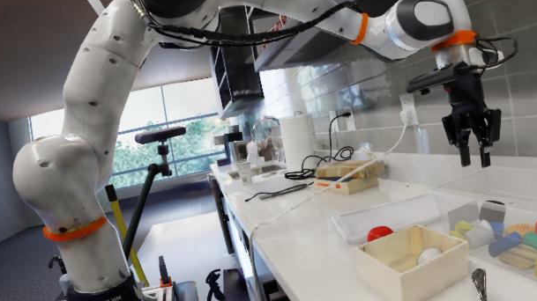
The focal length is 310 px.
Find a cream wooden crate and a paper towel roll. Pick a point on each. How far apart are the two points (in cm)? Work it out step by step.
Cream wooden crate: at (406, 292), depth ≈ 36.3 cm
Paper towel roll: at (298, 130), depth ≈ 181.5 cm
Difference across the image ≈ 32.7 cm
Depth difference = 181.5 - 36.3 = 145.2 cm
Total distance = √(difference across the image² + depth difference²) = √(32.7² + 145.2²) = 148.8 cm
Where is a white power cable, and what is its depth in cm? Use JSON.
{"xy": [406, 115], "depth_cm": 100.2}
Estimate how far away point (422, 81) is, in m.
0.49
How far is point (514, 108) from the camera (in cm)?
62.5
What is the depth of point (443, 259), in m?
0.38
